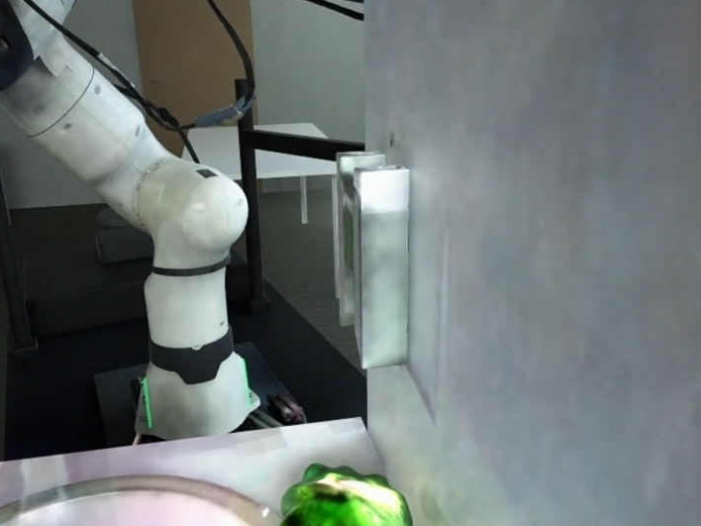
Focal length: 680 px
Camera-wise, the point at [541, 169] or the point at [604, 140], which is closer? Format: JSON
Answer:
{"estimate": "point at [604, 140]"}
Give me the range from the camera to the point at [191, 303]. Answer in cm. Format: JSON
Answer:
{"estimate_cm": 90}
Determine whether the point at [36, 275] is positioned at a distance of less than 99cm from the camera. Format: JSON
Answer:
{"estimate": false}
which is nearer, the point at [164, 404] or the point at [365, 212]
Format: JSON
Answer:
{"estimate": "point at [365, 212]"}
Depth to the point at [404, 475], please. Answer in cm. Format: JSON
Answer:
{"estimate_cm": 28}
